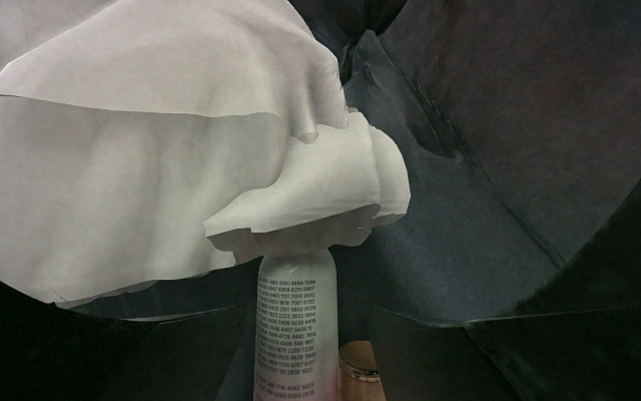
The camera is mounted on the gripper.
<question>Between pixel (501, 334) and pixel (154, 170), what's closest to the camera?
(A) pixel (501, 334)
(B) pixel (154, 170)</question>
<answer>(A)</answer>
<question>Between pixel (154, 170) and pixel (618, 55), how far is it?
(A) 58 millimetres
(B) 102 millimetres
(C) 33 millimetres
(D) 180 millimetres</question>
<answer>(D)</answer>
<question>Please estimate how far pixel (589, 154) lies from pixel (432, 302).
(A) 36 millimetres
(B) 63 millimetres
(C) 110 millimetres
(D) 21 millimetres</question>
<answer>(C)</answer>
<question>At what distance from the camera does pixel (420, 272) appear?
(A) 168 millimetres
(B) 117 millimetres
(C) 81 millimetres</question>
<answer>(B)</answer>
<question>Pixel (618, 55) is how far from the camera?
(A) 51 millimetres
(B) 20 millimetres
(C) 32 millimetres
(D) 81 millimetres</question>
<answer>(D)</answer>
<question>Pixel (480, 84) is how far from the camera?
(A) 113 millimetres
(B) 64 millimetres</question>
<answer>(A)</answer>
